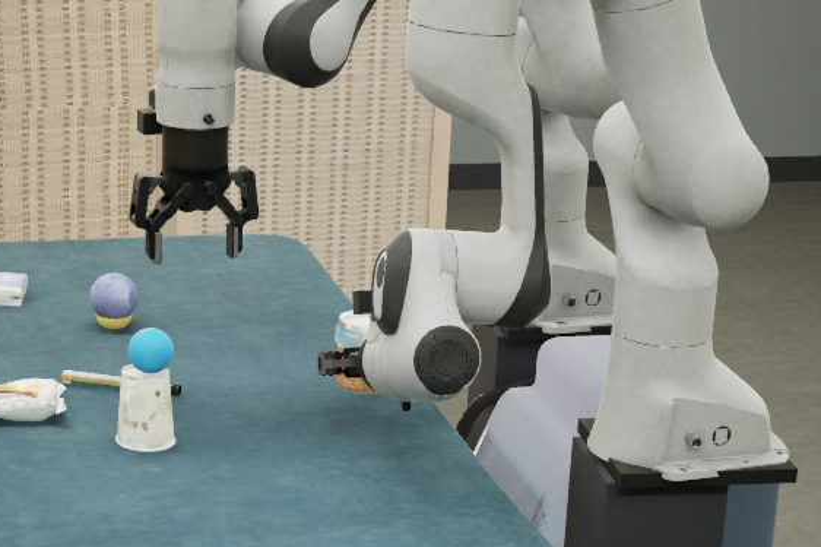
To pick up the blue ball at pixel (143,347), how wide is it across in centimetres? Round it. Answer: 5 cm
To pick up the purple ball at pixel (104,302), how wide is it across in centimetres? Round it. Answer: 6 cm
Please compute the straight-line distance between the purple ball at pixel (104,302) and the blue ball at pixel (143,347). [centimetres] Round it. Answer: 40 cm
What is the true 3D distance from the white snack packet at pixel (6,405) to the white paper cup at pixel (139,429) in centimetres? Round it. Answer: 17 cm
